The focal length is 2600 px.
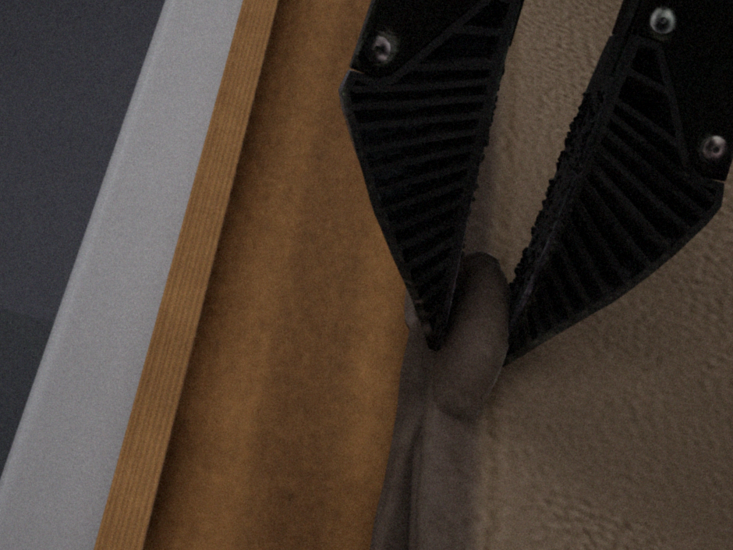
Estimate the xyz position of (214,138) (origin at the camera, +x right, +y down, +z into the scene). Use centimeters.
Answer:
(-3.3, -3.0, 56.3)

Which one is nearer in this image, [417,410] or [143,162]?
[417,410]

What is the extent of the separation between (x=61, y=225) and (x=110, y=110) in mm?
170

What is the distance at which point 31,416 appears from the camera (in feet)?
1.68

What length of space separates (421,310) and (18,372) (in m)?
1.32

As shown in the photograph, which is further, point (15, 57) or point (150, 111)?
point (15, 57)

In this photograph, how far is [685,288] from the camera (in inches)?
21.19

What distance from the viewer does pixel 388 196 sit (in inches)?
19.23

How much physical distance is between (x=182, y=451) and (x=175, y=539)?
0.085 ft

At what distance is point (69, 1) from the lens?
7.167 ft

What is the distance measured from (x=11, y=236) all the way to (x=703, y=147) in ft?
4.80

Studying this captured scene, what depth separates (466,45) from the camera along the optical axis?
0.49 m

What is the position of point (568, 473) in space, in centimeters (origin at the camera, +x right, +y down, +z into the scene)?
(3.7, 3.6, 47.5)

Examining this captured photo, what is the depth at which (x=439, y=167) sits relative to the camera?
0.48 metres

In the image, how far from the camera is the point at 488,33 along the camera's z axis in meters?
0.47

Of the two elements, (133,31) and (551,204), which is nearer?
(551,204)

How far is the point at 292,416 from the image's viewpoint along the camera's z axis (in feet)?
1.70

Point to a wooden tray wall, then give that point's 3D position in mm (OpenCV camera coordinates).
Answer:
(222, 160), at (-31, -25, 556)
